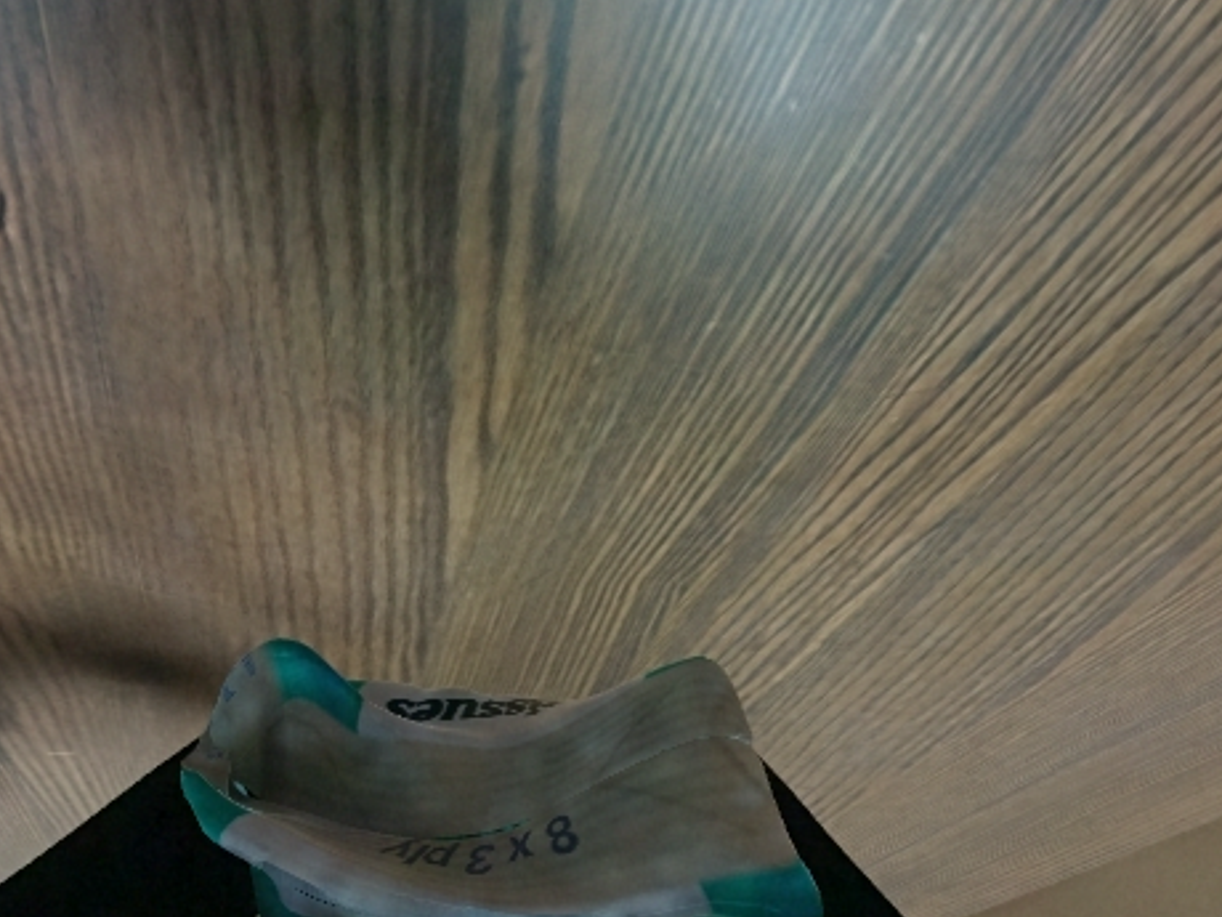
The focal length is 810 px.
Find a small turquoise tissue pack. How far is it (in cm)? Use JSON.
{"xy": [535, 809], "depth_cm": 6.6}
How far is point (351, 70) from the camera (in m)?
0.169
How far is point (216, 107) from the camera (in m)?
0.174
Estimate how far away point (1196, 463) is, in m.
0.267
